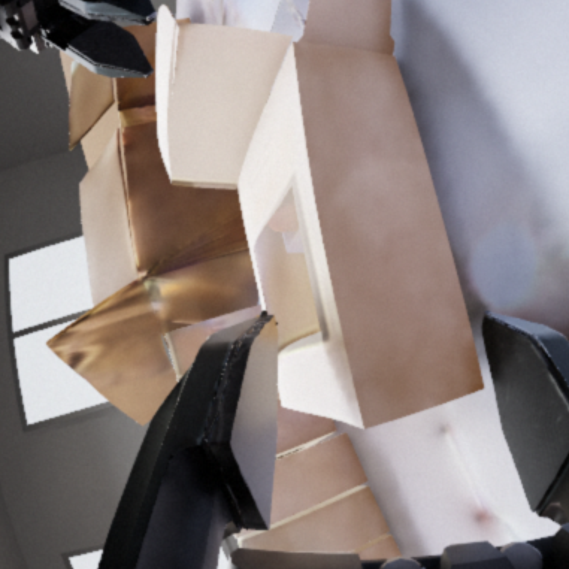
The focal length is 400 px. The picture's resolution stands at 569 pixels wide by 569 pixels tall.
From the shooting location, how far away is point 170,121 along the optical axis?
13.4cm

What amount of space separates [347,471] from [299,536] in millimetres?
50

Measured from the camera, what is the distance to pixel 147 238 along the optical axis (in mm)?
279

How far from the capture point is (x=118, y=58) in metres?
0.17

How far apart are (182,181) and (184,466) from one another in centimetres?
14.6

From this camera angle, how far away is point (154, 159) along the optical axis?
314 millimetres

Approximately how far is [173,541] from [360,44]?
128 mm

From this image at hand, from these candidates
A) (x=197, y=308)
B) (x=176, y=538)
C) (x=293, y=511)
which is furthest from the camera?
(x=197, y=308)

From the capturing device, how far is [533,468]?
6.0 centimetres

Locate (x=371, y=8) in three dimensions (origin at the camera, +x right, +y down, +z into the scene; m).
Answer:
(0.023, -0.085, 0.099)

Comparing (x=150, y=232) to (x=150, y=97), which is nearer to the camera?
(x=150, y=232)

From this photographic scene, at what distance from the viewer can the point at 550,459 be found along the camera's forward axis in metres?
0.05

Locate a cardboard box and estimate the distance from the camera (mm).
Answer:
[296,163], 100 mm

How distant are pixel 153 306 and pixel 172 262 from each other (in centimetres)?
5.0

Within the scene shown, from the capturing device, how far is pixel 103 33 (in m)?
0.17

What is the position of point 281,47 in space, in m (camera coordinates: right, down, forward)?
(-0.003, -0.070, 0.103)

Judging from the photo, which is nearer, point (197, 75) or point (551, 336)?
point (551, 336)

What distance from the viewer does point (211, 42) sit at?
3.95 inches
